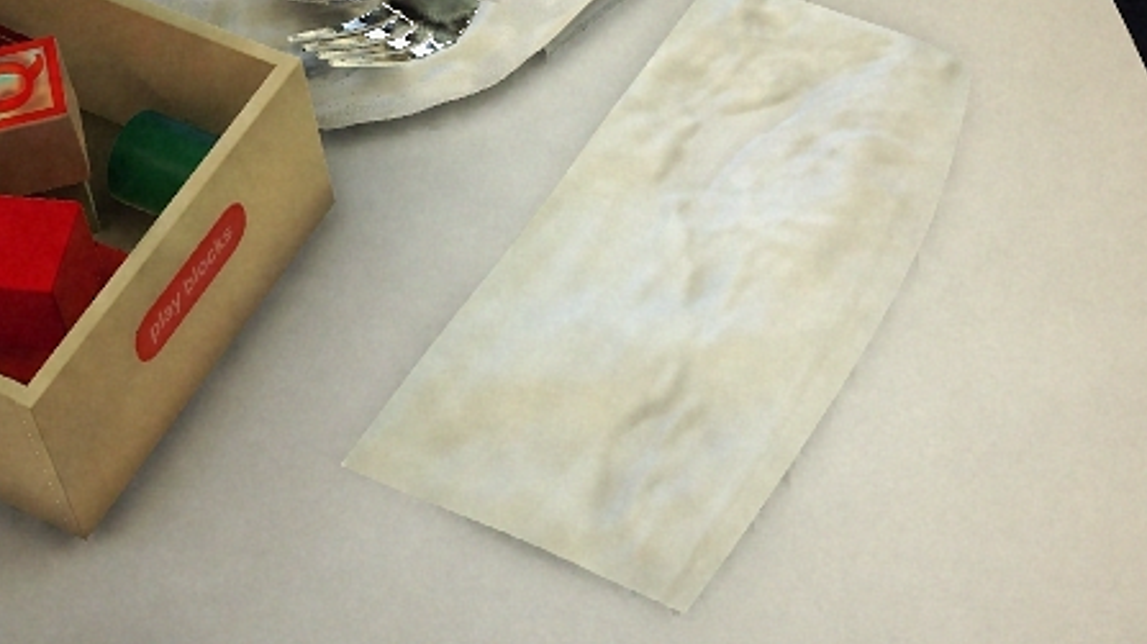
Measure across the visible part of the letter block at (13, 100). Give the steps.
Real size ≈ 4.1 cm
Edge pixels: (1, 46), (33, 192)
Apparent size = sqrt((33 - 1)^2 + (192 - 46)^2) = 149 px
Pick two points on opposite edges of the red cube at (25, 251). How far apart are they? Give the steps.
Real size ≈ 4.0 cm
Edge pixels: (17, 348), (30, 197)
Apparent size = sqrt((30 - 17)^2 + (348 - 197)^2) = 152 px
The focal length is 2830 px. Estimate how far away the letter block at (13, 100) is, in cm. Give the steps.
Depth = focal length * real size / apparent size = 2830 * 4.1 / 149 = 77.9 cm
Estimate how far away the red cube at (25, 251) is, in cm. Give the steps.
Depth = focal length * real size / apparent size = 2830 * 4.0 / 152 = 74.5 cm
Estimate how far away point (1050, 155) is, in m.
0.816
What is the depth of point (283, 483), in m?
0.762
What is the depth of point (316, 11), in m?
0.862
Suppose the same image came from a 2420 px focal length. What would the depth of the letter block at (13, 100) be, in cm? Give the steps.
Depth = focal length * real size / apparent size = 2420 * 4.1 / 149 = 66.6 cm
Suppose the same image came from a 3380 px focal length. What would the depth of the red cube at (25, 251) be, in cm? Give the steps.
Depth = focal length * real size / apparent size = 3380 * 4.0 / 152 = 88.9 cm
